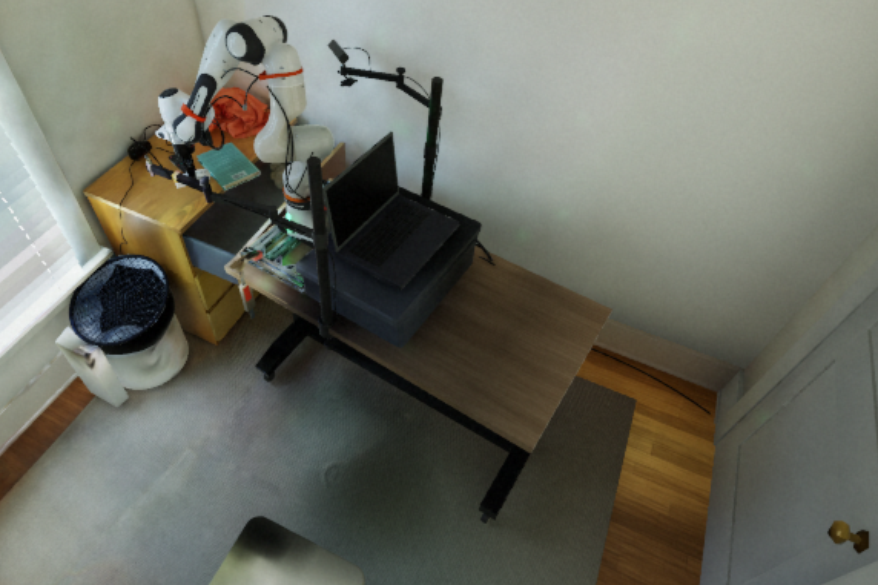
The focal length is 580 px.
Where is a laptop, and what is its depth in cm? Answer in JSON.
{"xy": [369, 220], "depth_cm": 190.5}
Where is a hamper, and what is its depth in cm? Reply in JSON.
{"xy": [143, 369], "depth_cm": 243.8}
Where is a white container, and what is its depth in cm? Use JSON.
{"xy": [97, 366], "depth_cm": 227.7}
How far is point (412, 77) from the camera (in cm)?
224.5
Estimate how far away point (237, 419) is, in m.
2.47
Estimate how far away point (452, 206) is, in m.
2.61
